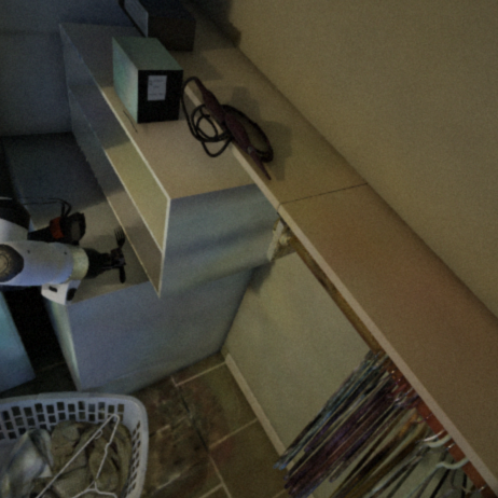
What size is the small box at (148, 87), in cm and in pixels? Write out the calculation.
Actual span ≈ 20.0 cm
Endpoints: (147, 37), (149, 122)
Span in pixels = √((149 - 147)² + (122 - 37)²) = 85 px
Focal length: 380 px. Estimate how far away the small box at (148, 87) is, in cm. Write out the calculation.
Distance = focal length · actual span / span in pixels = 380 · 20.0 / 85 = 89.4 cm
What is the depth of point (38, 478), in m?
1.33
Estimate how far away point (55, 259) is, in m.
0.74
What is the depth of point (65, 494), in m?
1.31
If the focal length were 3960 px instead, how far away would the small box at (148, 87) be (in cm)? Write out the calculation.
Distance = focal length · actual span / span in pixels = 3960 · 20.0 / 85 = 931.8 cm
